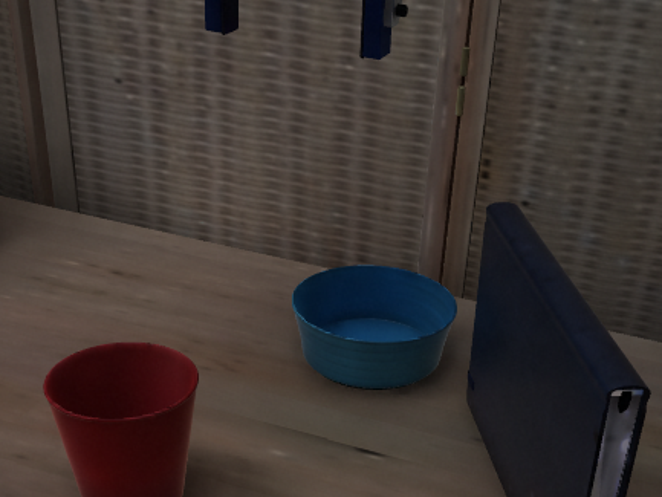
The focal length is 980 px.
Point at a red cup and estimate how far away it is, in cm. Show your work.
Location: (121, 421)
Opposite edges: (59, 435), (190, 435)
Apparent span = 190 - 59 = 131 px
Physical span: about 6.6 cm
Depth = focal length * physical span / apparent span = 980 * 6.6 / 131 = 49.4 cm
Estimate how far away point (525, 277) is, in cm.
54.0
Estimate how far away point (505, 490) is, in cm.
59.5
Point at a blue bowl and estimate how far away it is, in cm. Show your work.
Location: (381, 338)
Opposite edges: (298, 327), (450, 327)
Apparent span = 450 - 298 = 152 px
Physical span: about 10.5 cm
Depth = focal length * physical span / apparent span = 980 * 10.5 / 152 = 67.7 cm
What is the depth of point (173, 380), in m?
0.549
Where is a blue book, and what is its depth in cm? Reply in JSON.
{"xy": [558, 473], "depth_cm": 49.9}
